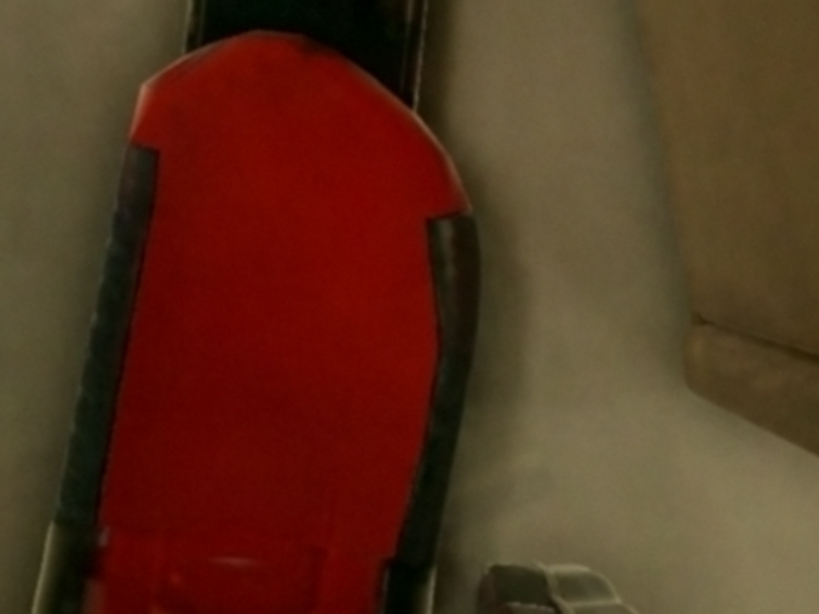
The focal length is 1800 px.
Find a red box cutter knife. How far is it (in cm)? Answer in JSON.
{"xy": [343, 268], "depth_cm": 14.7}
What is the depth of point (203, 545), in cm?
14.3
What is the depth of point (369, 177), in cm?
14.8
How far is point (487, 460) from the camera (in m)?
0.163
